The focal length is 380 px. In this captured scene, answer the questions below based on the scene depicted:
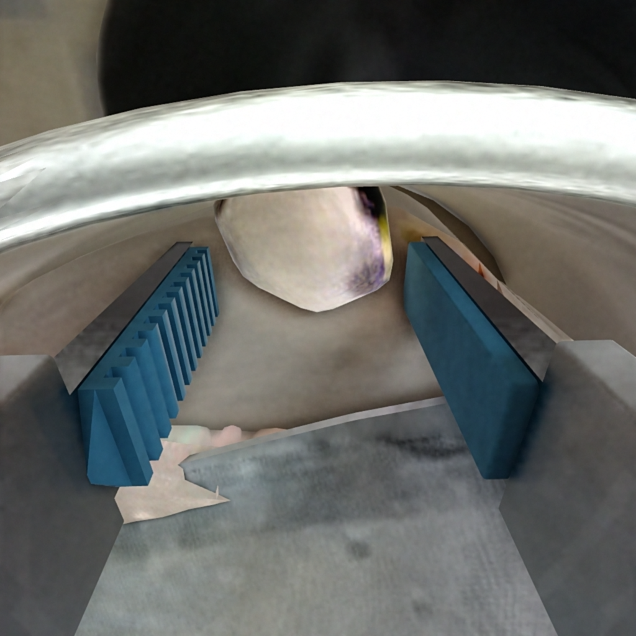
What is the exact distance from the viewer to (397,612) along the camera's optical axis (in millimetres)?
81

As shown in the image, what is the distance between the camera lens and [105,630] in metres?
0.10

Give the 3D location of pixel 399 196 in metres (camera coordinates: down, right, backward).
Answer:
(-0.038, 0.025, -0.119)

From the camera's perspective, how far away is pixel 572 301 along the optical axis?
0.586 feet

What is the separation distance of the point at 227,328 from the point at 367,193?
0.04m

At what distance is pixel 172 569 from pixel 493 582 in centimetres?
7.1

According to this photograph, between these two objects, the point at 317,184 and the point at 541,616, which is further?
the point at 541,616

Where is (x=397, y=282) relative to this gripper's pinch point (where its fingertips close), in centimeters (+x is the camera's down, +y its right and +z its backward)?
(0.1, 2.1, -0.2)

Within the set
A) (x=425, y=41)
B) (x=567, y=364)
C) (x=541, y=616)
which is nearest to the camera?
(x=567, y=364)

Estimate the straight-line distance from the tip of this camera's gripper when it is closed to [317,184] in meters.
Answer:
0.04

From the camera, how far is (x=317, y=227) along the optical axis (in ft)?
0.22

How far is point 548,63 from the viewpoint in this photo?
0.731 feet

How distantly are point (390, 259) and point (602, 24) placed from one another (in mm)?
250

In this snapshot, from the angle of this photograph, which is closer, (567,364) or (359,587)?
(567,364)

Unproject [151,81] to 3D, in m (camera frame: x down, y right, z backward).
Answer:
(-0.141, -0.099, -0.229)

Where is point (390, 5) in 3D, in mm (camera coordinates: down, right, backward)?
(-173, 40, -212)

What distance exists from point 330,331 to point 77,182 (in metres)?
0.06

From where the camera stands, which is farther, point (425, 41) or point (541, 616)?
point (425, 41)

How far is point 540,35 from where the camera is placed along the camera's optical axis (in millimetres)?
216

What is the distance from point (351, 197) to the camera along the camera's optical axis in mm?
67

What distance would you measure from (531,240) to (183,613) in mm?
174

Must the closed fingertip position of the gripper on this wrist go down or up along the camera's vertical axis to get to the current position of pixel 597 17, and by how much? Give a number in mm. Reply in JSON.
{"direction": "up", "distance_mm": 156}

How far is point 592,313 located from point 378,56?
0.596ft

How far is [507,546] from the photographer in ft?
0.25

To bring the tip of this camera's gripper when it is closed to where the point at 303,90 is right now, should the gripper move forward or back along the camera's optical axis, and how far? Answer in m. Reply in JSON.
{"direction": "back", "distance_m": 0.046}

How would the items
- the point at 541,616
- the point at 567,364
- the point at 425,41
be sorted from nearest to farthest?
the point at 567,364, the point at 541,616, the point at 425,41

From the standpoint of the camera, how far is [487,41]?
219 mm
